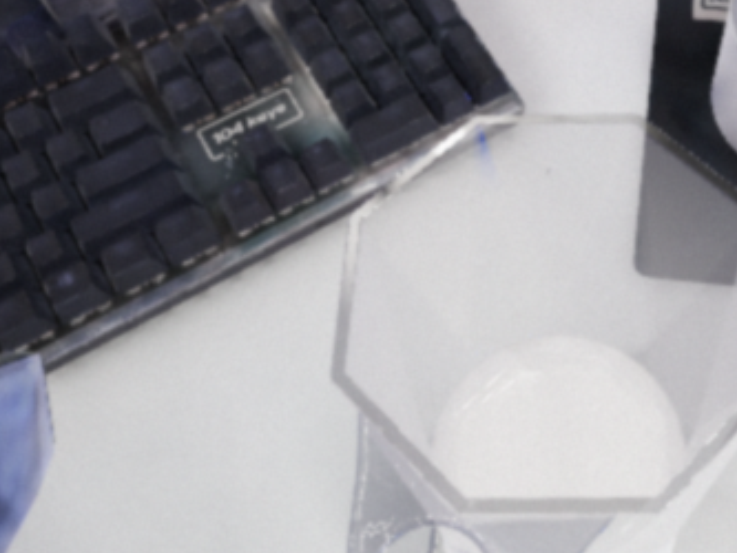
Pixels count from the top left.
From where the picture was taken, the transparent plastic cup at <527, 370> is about 26 cm away.
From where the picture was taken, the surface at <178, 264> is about 42 cm away.
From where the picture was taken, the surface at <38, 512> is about 41 cm away.
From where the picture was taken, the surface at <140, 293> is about 42 cm away.
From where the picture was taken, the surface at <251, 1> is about 46 cm away.
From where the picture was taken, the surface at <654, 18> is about 47 cm away.
